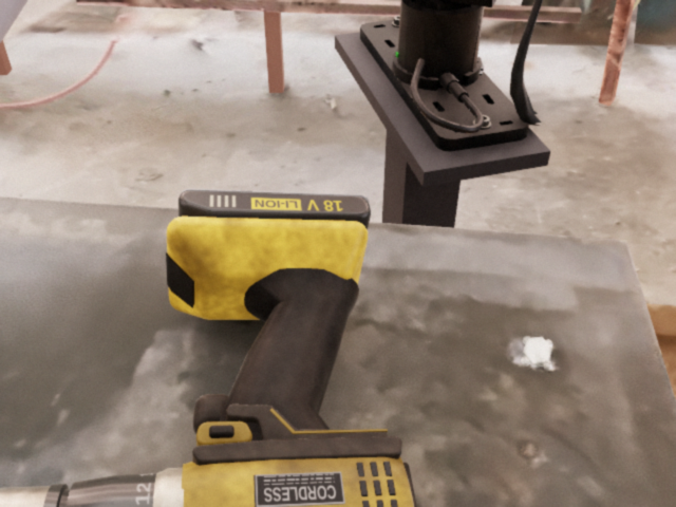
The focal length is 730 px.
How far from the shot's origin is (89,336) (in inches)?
15.42

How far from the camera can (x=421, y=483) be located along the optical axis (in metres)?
0.326

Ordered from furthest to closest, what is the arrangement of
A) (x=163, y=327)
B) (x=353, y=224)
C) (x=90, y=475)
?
1. (x=163, y=327)
2. (x=353, y=224)
3. (x=90, y=475)

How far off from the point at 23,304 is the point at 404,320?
21.4 centimetres

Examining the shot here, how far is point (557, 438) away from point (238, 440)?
156mm

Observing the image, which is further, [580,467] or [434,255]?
[434,255]

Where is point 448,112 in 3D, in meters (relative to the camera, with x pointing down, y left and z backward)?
(-0.102, -0.080, -0.529)

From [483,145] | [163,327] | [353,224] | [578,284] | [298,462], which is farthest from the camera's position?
[483,145]

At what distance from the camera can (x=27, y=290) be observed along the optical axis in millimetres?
418

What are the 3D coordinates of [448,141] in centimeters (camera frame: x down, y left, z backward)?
(-7.8, -7.6, -50.3)

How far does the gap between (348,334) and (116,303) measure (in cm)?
13.2

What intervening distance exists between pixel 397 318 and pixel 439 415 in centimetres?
6.7

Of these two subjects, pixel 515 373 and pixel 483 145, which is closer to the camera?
pixel 515 373

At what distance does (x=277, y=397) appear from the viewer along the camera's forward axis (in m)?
0.300

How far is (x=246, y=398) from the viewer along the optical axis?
0.299 meters

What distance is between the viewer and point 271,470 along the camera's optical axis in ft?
0.881

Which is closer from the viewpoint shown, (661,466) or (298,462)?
(298,462)

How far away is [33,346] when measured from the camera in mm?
386

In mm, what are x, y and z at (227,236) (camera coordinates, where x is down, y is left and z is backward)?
(-8, 53, -347)

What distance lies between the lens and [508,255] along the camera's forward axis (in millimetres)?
442

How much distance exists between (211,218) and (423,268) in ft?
0.462

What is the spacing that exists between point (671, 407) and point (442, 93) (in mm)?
288

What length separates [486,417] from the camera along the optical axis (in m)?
0.352
